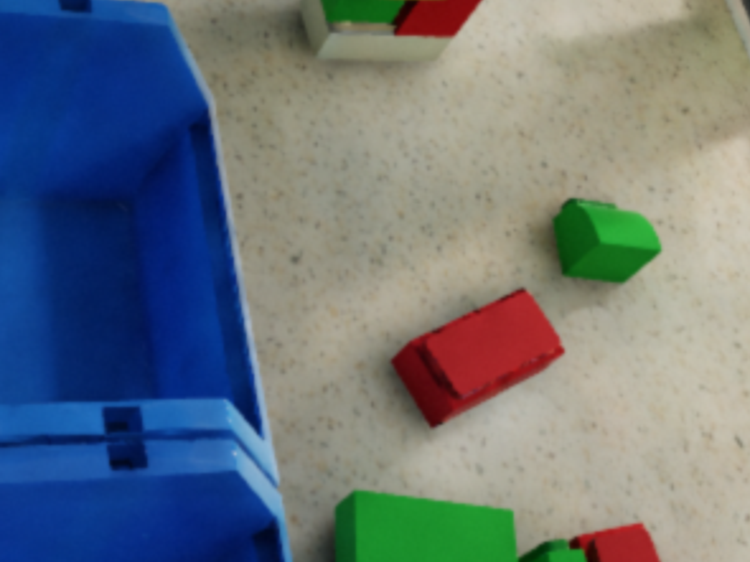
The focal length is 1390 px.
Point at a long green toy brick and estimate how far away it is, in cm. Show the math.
Pixel: (390, 532)
Edge pixels: (335, 540), (518, 559)
Size in pixels = sqrt((518 - 335)^2 + (559 - 540)^2) = 184 px
Actual size: about 6.7 cm
Distance = focal length * actual size / size in pixels = 1390 * 6.7 / 184 = 50.6 cm
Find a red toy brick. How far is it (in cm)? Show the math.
Pixel: (512, 334)
Edge pixels: (408, 391), (548, 321)
Size in pixels = sqrt((548 - 408)^2 + (391 - 321)^2) = 157 px
Actual size: about 6.6 cm
Distance = focal length * actual size / size in pixels = 1390 * 6.6 / 157 = 58.4 cm
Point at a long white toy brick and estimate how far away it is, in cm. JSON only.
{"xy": [359, 47], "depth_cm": 63.1}
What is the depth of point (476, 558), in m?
0.50
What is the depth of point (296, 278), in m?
0.56
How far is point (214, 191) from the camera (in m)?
0.50
